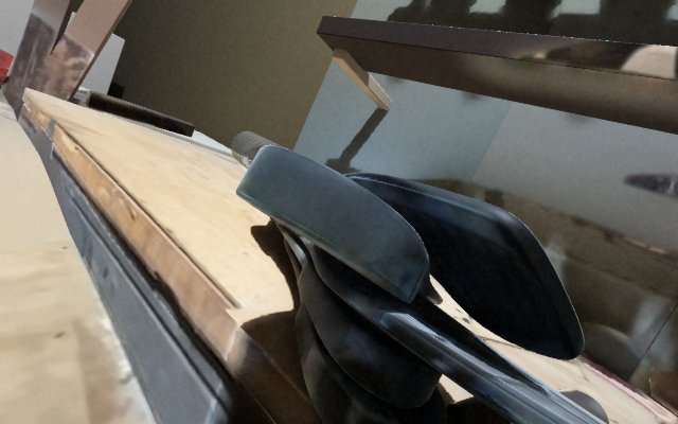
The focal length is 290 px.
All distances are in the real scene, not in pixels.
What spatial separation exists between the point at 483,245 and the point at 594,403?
0.144 meters

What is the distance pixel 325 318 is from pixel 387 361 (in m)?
0.028

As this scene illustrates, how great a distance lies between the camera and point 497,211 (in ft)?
0.241

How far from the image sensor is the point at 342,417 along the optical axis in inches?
3.59

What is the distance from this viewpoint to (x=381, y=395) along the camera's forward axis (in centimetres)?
9.1

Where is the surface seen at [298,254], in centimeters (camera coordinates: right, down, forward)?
(-2.3, 2.4, 16.5)

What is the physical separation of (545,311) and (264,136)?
2.637 ft

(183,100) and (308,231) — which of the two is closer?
(308,231)

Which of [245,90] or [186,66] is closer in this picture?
[245,90]

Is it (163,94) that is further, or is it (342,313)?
(163,94)

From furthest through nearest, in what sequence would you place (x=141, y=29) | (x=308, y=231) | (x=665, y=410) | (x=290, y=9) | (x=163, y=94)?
(x=141, y=29), (x=163, y=94), (x=290, y=9), (x=665, y=410), (x=308, y=231)

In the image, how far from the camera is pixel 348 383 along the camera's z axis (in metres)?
0.096

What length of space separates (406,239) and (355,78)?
435 mm

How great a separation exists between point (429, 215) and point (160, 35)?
152.9 centimetres

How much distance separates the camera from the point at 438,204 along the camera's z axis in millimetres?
87

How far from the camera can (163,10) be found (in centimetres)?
121.7

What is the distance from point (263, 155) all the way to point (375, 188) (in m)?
0.050

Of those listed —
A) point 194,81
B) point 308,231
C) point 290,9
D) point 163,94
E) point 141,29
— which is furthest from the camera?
point 141,29

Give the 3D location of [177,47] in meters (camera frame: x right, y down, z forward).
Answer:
(-0.615, -0.628, 1.116)

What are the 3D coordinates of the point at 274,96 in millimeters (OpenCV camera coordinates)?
(-174, -313, 797)

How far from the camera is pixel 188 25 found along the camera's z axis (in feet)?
3.590

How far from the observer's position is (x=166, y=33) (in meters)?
1.176

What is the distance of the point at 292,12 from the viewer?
31.57 inches
